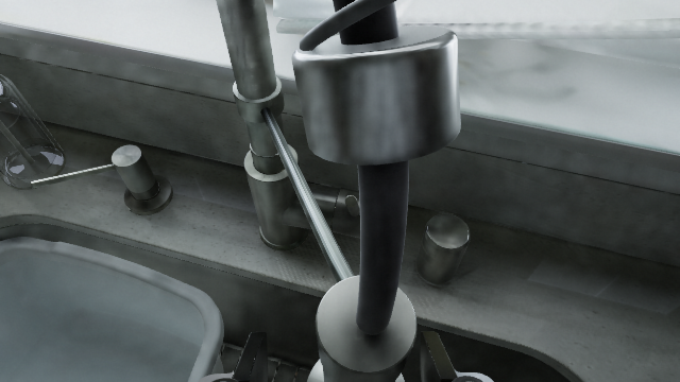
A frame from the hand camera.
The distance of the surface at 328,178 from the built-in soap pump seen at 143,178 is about 0.196 metres.
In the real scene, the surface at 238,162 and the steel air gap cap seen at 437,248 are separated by 0.262 metres, point to point.
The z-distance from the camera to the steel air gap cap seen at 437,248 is 0.413 metres.
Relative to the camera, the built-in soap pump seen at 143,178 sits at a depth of 0.483 metres.
